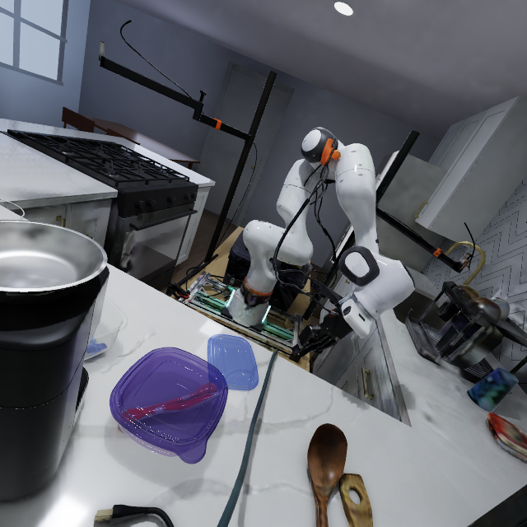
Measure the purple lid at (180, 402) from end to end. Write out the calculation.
Actual size ≈ 17.2 cm
Edges: (124, 373), (218, 423)
Size in pixels = √((218 − 124)² + (423 − 373)²) = 106 px
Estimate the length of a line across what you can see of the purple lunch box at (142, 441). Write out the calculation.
Actual size ≈ 8.6 cm
Edges: (122, 430), (171, 456)
Size in pixels = √((171 − 122)² + (456 − 430)²) = 55 px
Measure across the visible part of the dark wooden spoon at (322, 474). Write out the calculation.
Actual size ≈ 5.8 cm
Edges: (308, 472), (339, 477)
Size in pixels = √((339 − 308)² + (477 − 472)²) = 31 px
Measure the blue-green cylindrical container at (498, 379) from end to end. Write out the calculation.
Actual size ≈ 15.0 cm
Edges: (476, 404), (509, 371)
Size in pixels = √((509 − 476)² + (404 − 371)²) = 47 px
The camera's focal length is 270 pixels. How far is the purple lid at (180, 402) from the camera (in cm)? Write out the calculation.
Depth = focal length × actual size ÷ size in pixels = 270 × 17.2 ÷ 106 = 43.8 cm
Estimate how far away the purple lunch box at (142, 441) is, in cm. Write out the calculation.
Depth = focal length × actual size ÷ size in pixels = 270 × 8.6 ÷ 55 = 42.2 cm
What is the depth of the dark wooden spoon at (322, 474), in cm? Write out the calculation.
Depth = focal length × actual size ÷ size in pixels = 270 × 5.8 ÷ 31 = 50.5 cm
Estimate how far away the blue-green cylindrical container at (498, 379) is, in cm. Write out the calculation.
Depth = focal length × actual size ÷ size in pixels = 270 × 15.0 ÷ 47 = 86.2 cm
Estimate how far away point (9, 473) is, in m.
0.291
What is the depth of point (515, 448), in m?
0.727
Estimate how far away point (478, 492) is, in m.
0.589
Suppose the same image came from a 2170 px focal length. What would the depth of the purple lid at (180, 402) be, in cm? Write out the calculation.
Depth = focal length × actual size ÷ size in pixels = 2170 × 17.2 ÷ 106 = 352.1 cm
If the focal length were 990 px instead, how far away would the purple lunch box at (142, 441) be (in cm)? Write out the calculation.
Depth = focal length × actual size ÷ size in pixels = 990 × 8.6 ÷ 55 = 154.8 cm
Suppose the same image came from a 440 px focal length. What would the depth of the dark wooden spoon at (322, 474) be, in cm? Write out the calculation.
Depth = focal length × actual size ÷ size in pixels = 440 × 5.8 ÷ 31 = 82.3 cm
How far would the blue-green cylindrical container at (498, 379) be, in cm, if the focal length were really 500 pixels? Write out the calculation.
Depth = focal length × actual size ÷ size in pixels = 500 × 15.0 ÷ 47 = 159.6 cm
